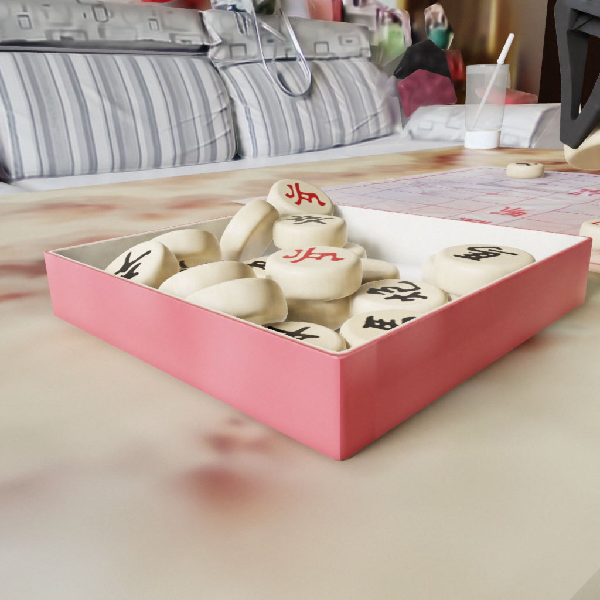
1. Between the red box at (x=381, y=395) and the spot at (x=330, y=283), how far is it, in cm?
8.4
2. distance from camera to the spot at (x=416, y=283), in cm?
29.1
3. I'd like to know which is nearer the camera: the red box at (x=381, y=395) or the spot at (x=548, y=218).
red box at (x=381, y=395)
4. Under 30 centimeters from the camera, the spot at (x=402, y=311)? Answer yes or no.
yes
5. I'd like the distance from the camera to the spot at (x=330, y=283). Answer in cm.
26.4
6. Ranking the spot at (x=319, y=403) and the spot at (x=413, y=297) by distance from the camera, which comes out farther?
spot at (x=413, y=297)
